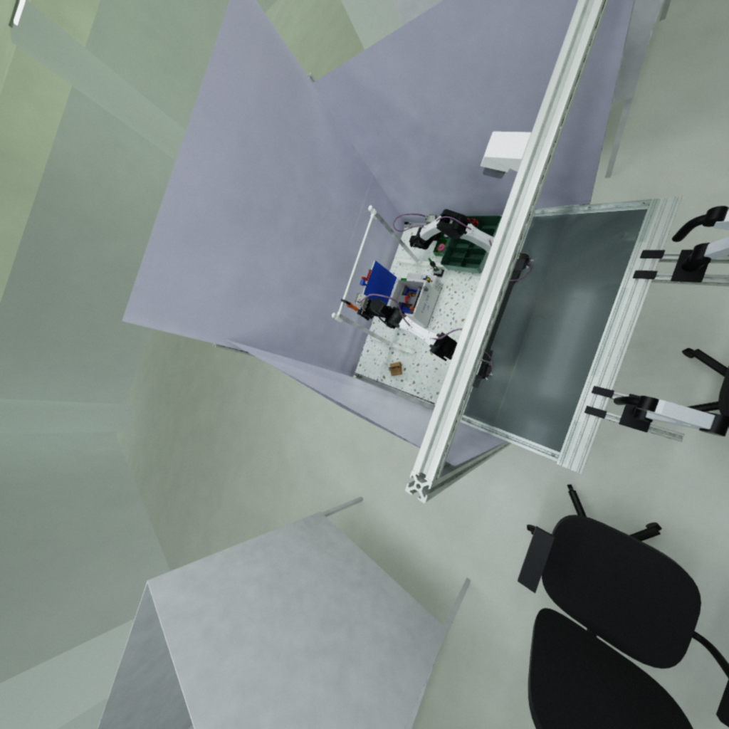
The lidded box at <380, 275> lies at roughly 1428 millimeters from the camera.
The spot at pixel <535, 0> sits 681 millimeters from the camera.
Measured from the camera, the spot at pixel <438, 0> is 1251 millimeters away.
Comparing the spot at pixel <466, 258> with the spot at pixel <460, 404>, the nearer to the camera is the spot at pixel <460, 404>.
The z-distance from the camera to the spot at pixel <213, 330> is 1062 millimeters.
Measured from the camera, the spot at pixel <670, 577> is 1044 millimeters away.
